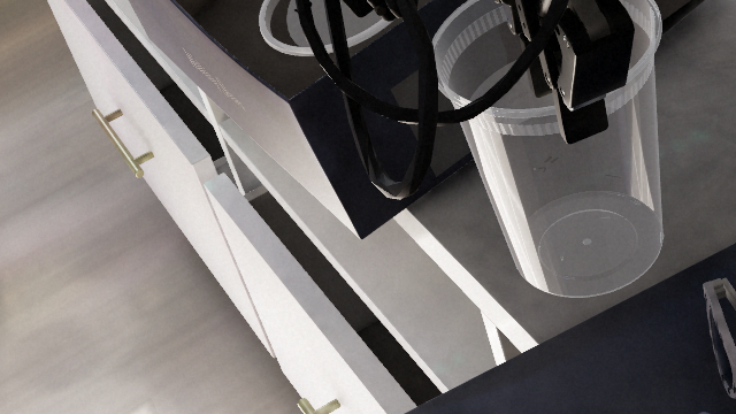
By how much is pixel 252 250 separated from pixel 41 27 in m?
1.166

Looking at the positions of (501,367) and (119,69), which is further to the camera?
(119,69)

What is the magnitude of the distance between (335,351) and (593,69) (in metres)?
0.612

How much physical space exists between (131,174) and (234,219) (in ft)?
2.399

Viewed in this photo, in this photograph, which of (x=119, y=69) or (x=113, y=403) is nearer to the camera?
(x=119, y=69)

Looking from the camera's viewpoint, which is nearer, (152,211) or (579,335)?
(579,335)

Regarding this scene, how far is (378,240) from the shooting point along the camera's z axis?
4.101 feet

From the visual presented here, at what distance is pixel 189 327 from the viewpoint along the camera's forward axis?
6.068 ft

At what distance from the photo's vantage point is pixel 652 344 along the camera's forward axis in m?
0.791

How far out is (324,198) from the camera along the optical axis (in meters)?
0.967

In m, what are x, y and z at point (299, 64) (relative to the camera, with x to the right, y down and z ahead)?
(-0.046, -0.096, 1.091)

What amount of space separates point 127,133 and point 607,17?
1.215 metres

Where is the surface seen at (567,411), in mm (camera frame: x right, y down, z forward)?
(95, 98, 773)

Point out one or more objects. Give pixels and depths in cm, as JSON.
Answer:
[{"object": "white sunglasses", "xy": [718, 291], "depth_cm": 75.5}]

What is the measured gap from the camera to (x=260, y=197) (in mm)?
1449

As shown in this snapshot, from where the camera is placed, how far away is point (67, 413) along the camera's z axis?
179.5cm

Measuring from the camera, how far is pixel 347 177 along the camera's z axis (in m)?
0.925

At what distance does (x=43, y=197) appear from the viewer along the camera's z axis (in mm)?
2107
